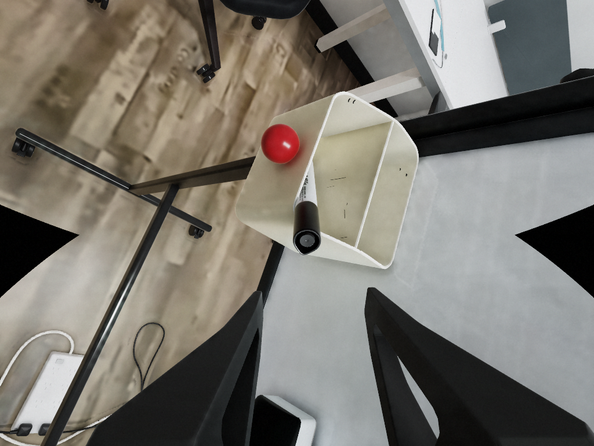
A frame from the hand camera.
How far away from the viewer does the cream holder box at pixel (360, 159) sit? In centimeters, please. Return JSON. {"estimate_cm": 26.2}
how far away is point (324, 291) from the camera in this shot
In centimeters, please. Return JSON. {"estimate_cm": 29.4}
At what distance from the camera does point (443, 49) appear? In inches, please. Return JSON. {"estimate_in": 37.9}
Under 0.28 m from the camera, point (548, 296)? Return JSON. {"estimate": true}
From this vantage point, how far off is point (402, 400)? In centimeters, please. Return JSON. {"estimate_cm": 10.0}
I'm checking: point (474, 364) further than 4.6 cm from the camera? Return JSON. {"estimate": true}
